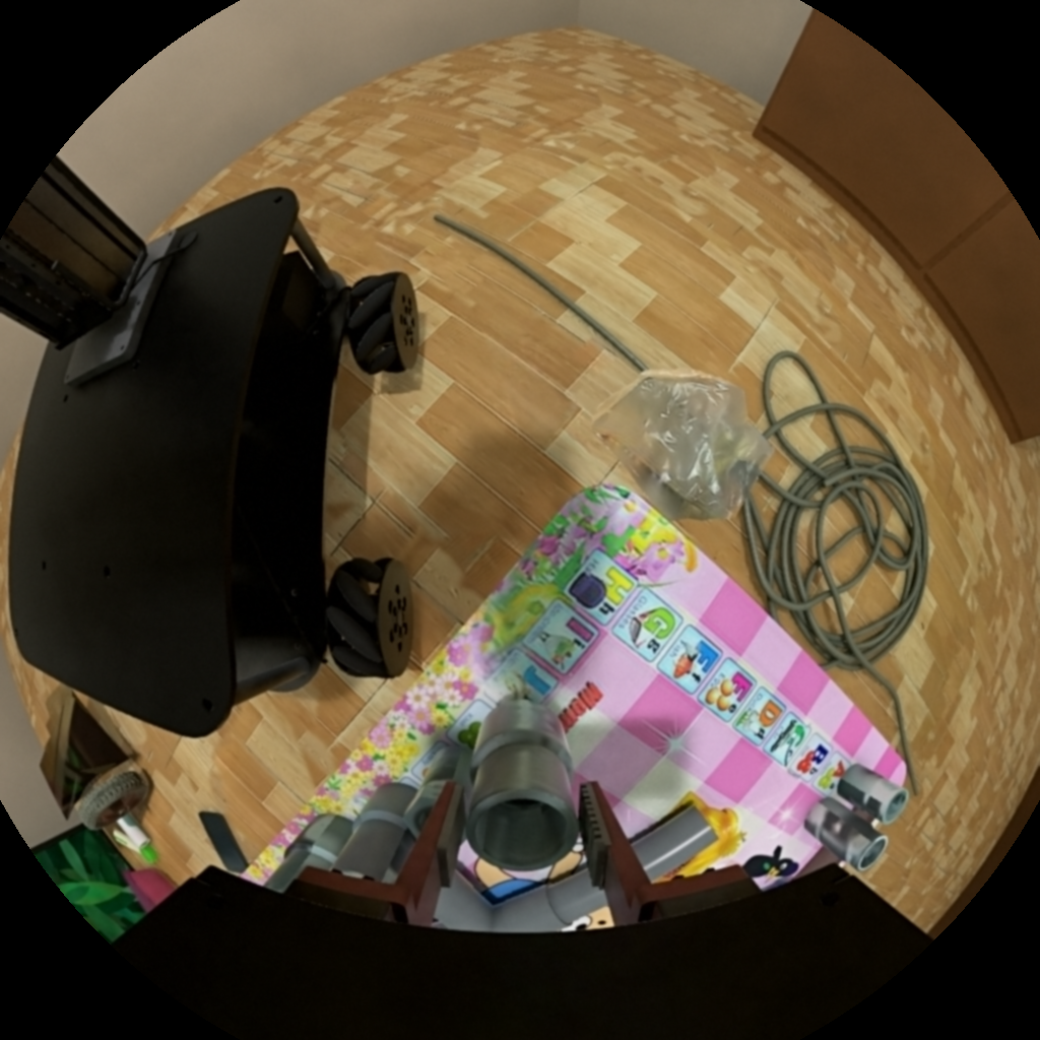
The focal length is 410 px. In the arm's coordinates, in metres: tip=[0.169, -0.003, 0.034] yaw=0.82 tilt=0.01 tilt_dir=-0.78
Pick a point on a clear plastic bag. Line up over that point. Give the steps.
Clear plastic bag: at (705, 450)
Where the gripper would land: (521, 716)
Offset right in the image: about 0.202 m
Offset up in the image: about 0.213 m
Image right, in the arm's axes = (cos(yaw), sin(yaw)) = (cos(0.82), sin(0.82)) = (0.682, 0.731)
Image up, in the arm's axes = (-sin(yaw), cos(yaw)) = (-0.731, 0.682)
Move = offset right * image right + offset up * image up = 0.202 * (0.682, 0.731) + 0.213 * (-0.731, 0.682) = (-0.018, 0.293) m
Goal = tip + move = (0.169, -0.003) + (-0.018, 0.293) = (0.151, 0.290) m
Distance to move = sqrt((-0.018)^2 + 0.293^2) = 0.294 m
Lined up to begin with (within 0.02 m)? 0.294 >= 0.02, so no
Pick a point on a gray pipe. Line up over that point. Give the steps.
Gray pipe: at (690, 833)
Where the gripper would land: (521, 716)
Offset right in the image: about 0.105 m
Offset up in the image: about -0.082 m
Image right, in the arm's axes = (cos(yaw), sin(yaw)) = (cos(0.82), sin(0.82)) = (0.682, 0.731)
Image up, in the arm's axes = (-sin(yaw), cos(yaw)) = (-0.731, 0.682)
Move = offset right * image right + offset up * image up = 0.105 * (0.682, 0.731) + (-0.082) * (-0.731, 0.682) = (0.132, 0.021) m
Goal = tip + move = (0.169, -0.003) + (0.132, 0.021) = (0.301, 0.018) m
Distance to move = sqrt(0.132^2 + 0.021^2) = 0.134 m
Lined up to begin with (within 0.02 m)? 0.134 >= 0.02, so no
